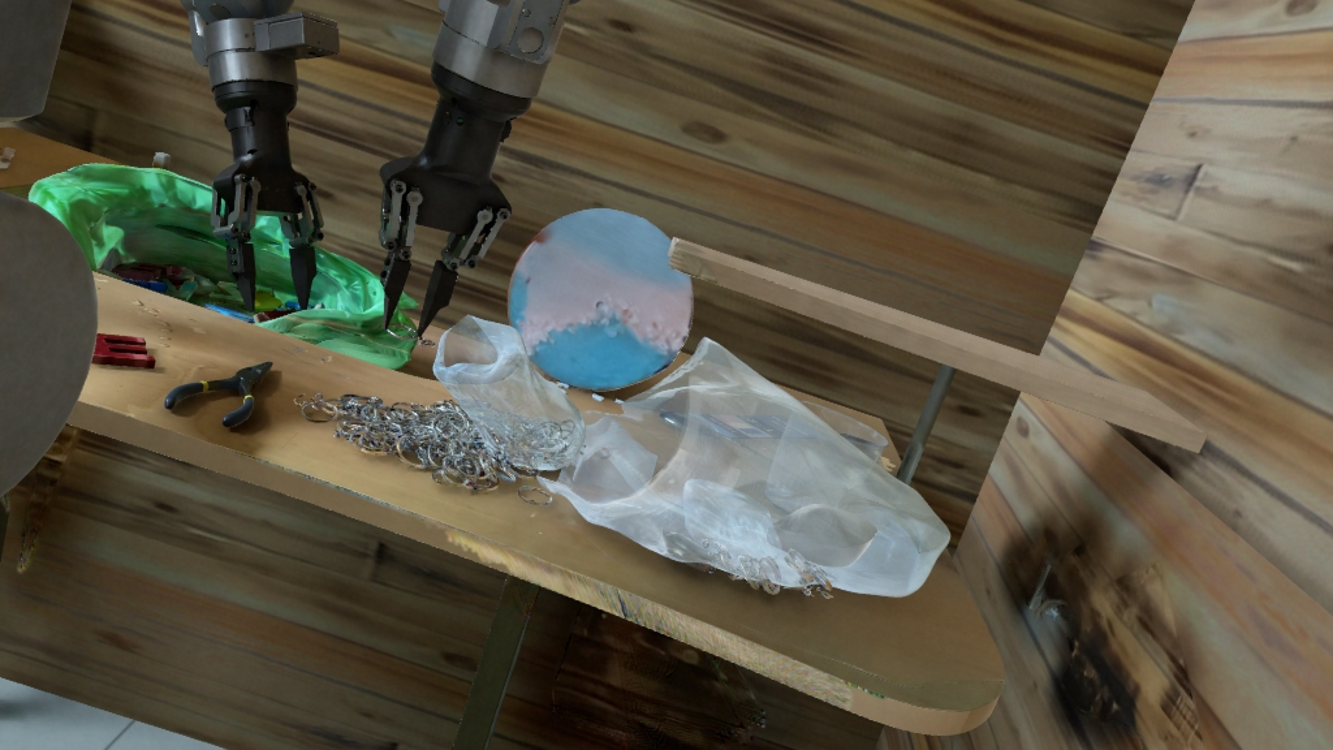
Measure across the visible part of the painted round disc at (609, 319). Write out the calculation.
Actual size ≈ 17.2 cm
Edges: (556, 220), (643, 381)
Size in the image = √((643 − 556)² + (381 − 220)²) = 183 px
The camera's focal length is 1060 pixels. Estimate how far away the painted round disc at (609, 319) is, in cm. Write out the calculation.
Depth = focal length × actual size ÷ size in the image = 1060 × 17.2 ÷ 183 = 99.6 cm
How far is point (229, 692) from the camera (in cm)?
144.1
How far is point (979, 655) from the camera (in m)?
0.715
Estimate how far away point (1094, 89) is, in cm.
119.8
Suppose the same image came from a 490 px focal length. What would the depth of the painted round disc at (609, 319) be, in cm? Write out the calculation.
Depth = focal length × actual size ÷ size in the image = 490 × 17.2 ÷ 183 = 46.1 cm
